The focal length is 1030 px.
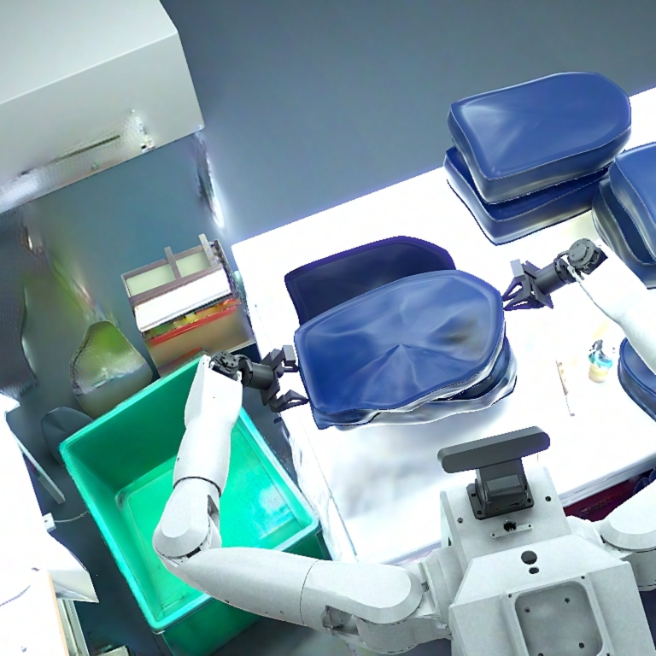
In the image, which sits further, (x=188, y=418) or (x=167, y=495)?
(x=167, y=495)

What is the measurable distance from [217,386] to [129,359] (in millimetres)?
1328

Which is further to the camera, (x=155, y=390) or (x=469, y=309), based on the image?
(x=155, y=390)

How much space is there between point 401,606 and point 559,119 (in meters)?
1.590

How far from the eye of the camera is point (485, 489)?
5.289ft

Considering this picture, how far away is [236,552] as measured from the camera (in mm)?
1821

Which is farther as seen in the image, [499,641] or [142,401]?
[142,401]

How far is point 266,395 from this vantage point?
228.1cm

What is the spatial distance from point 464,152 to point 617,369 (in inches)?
28.22

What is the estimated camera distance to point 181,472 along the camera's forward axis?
1.987 metres

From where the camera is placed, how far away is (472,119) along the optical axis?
2817 mm

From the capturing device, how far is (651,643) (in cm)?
146.5

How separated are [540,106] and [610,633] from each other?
1.701 metres

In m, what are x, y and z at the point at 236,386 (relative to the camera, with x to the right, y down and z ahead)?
(-0.193, 0.123, 2.169)

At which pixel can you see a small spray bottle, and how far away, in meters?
(598, 375), 2.619 meters

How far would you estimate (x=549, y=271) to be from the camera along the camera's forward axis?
7.271 ft

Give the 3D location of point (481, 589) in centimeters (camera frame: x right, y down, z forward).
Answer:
(22.6, 38.6, 151.7)

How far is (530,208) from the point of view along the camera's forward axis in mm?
2819
